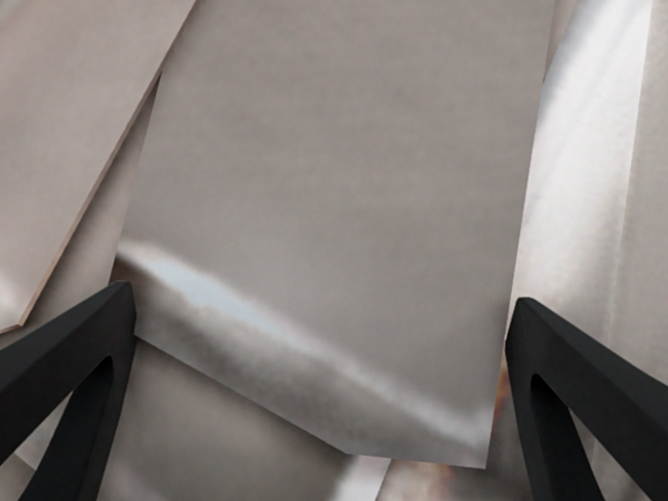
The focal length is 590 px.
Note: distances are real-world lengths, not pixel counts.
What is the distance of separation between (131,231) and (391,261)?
5.6 centimetres

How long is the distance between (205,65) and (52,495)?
3.71 inches

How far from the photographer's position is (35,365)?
0.079 meters

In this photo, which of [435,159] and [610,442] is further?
[435,159]

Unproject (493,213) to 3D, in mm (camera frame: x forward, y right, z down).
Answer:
(127, 34, -8)

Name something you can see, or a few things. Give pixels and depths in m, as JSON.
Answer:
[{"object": "beige panel", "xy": [363, 56], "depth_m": 0.138}]

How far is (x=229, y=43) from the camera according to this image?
13.9 centimetres

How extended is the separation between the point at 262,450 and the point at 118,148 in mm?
72

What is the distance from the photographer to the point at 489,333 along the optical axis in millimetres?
120

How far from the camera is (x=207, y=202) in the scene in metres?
0.127

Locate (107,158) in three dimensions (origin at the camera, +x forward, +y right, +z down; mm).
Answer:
(127, -50, -20)

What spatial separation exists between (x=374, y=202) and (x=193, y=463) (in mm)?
64

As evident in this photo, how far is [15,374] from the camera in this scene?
7.6 cm

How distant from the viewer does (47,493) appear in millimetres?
97

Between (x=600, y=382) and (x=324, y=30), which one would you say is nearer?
(x=600, y=382)

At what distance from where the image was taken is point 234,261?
124mm

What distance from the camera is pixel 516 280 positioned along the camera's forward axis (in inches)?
5.23

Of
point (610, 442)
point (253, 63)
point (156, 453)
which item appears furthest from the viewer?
point (253, 63)
